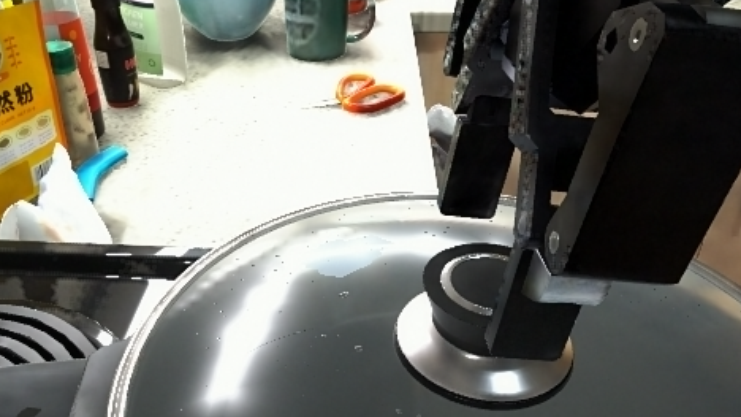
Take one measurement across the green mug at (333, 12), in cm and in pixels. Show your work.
True span ≈ 12.0 cm
Opposite edges: (285, 12), (376, 12)
Apparent span = 376 − 285 = 91 px
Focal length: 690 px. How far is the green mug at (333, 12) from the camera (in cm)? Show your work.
Depth = focal length × true span / apparent span = 690 × 12.0 / 91 = 91.0 cm
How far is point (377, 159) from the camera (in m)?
0.684
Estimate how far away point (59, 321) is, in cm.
38.5
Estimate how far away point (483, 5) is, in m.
0.204
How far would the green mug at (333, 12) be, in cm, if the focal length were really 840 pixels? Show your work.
Depth = focal length × true span / apparent span = 840 × 12.0 / 91 = 110.8 cm
